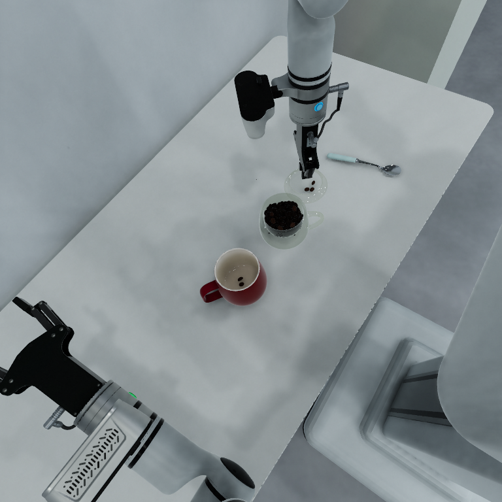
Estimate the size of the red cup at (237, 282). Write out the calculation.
Real size ≈ 9.9 cm
Edges: (214, 269), (261, 296)
Apparent size = √((261 - 214)² + (296 - 269)²) = 54 px
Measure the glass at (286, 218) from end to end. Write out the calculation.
Real size ≈ 10.2 cm
Edges: (264, 241), (303, 202)
Apparent size = √((303 - 264)² + (241 - 202)²) = 55 px
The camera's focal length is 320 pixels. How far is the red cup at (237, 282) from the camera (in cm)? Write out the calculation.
Distance from the camera = focal length · real size / apparent size = 320 · 9.9 / 54 = 58.7 cm
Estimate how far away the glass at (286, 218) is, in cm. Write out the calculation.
Distance from the camera = focal length · real size / apparent size = 320 · 10.2 / 55 = 59.3 cm
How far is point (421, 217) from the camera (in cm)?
62.6
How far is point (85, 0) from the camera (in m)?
0.513
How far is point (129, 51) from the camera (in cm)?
61.5
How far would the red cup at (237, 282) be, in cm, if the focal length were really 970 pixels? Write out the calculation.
Distance from the camera = focal length · real size / apparent size = 970 · 9.9 / 54 = 177.8 cm
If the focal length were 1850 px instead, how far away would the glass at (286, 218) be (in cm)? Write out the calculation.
Distance from the camera = focal length · real size / apparent size = 1850 · 10.2 / 55 = 343.1 cm
